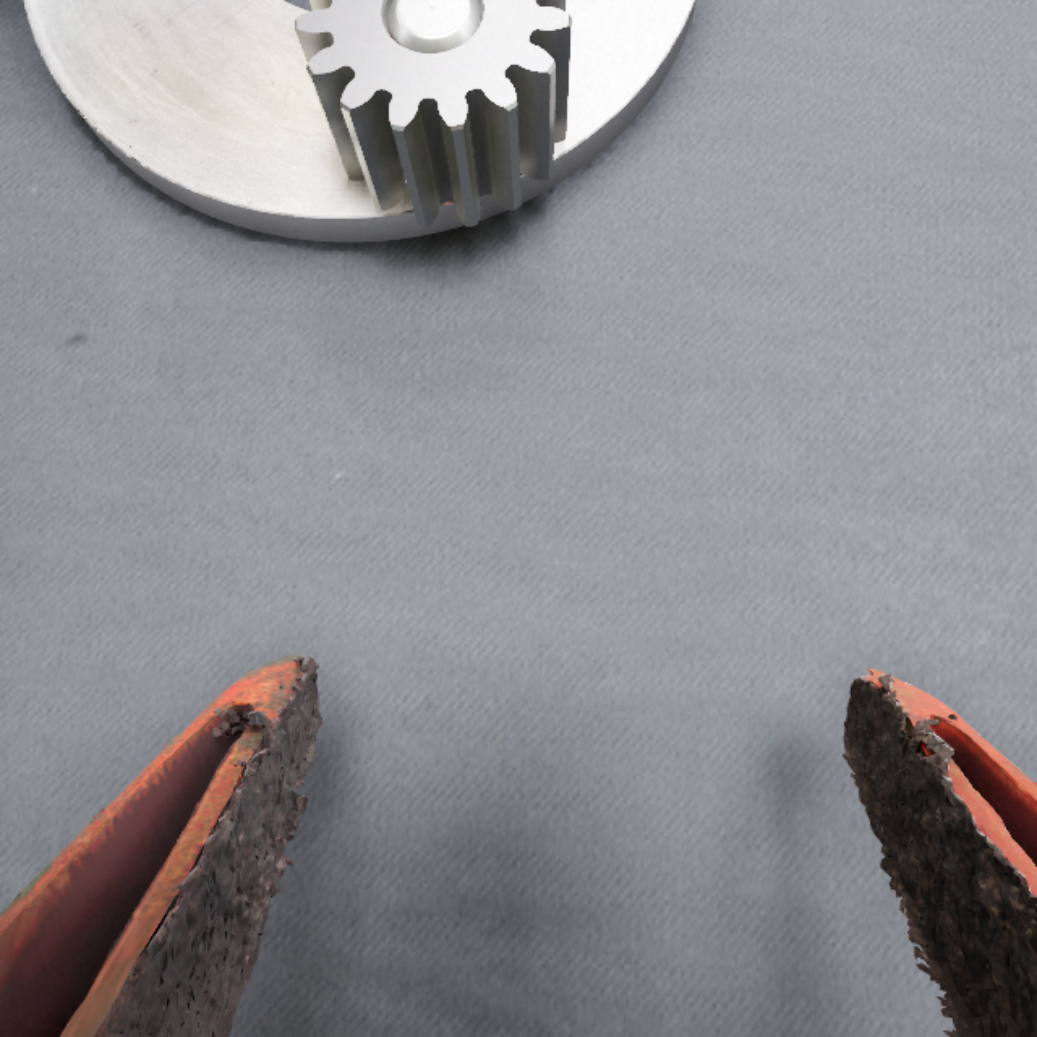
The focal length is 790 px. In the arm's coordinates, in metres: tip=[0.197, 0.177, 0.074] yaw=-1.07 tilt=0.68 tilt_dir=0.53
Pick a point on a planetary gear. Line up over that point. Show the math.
Planetary gear: at (516, 75)
Spot straight below the gripper: (569, 721)
Gap right in the image: about -0.011 m
Gap up in the image: about 0.096 m
Image right, in the arm's axes = (cos(yaw), sin(yaw)) = (cos(-1.07), sin(-1.07)) = (0.480, -0.877)
Image up, in the arm's axes = (-sin(yaw), cos(yaw)) = (0.877, 0.480)
Move = gap right * image right + gap up * image up = -0.011 * (0.480, -0.877) + 0.096 * (0.877, 0.480) = (0.079, 0.056) m
New position = tip + move = (0.197, 0.177) + (0.079, 0.056) = (0.276, 0.233) m
Distance to move = sqrt(0.079^2 + 0.056^2) = 0.097 m
Lined up before the move (within 0.02 m)? 0.097 >= 0.02, so no
